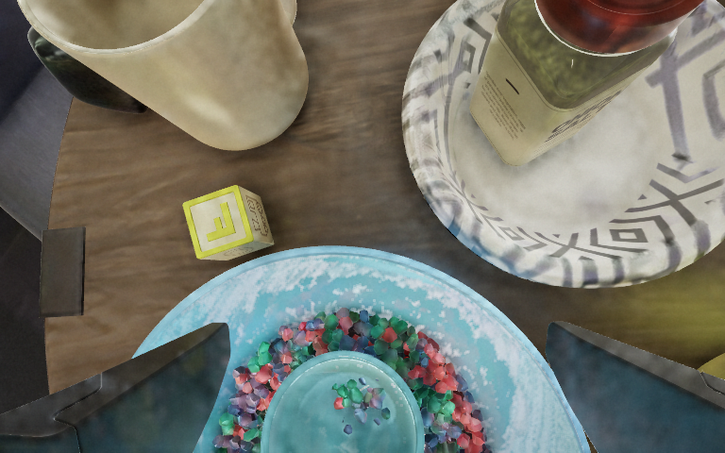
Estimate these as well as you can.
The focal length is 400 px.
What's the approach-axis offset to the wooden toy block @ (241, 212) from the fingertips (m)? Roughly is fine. 0.09 metres
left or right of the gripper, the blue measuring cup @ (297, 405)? left
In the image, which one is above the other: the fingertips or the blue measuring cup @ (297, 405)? the fingertips
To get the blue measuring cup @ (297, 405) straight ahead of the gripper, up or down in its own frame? down
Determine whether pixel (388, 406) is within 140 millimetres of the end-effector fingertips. yes
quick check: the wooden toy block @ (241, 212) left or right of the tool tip left
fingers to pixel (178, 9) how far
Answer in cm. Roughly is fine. 20 centimetres
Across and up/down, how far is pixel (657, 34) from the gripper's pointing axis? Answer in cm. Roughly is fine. right: 7 centimetres, up: 8 centimetres
